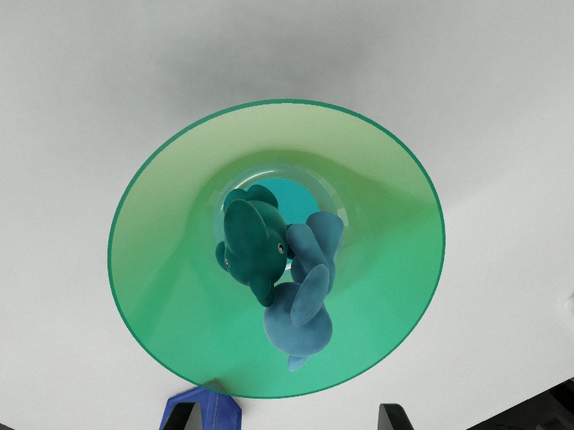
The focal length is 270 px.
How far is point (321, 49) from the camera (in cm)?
15.7
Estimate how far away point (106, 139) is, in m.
0.162
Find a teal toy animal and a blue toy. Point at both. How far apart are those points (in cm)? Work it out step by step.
Teal toy animal: at (260, 251), depth ≈ 13.0 cm
Blue toy: at (298, 335), depth ≈ 13.0 cm
Offset across the image ≈ 4.4 cm
Depth offset = 13.0 - 13.0 = 0.0 cm
Straight-line distance = √(offset across the image² + depth offset²) = √(4.4² + 0.0²) = 4.4 cm
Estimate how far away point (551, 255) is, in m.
0.247
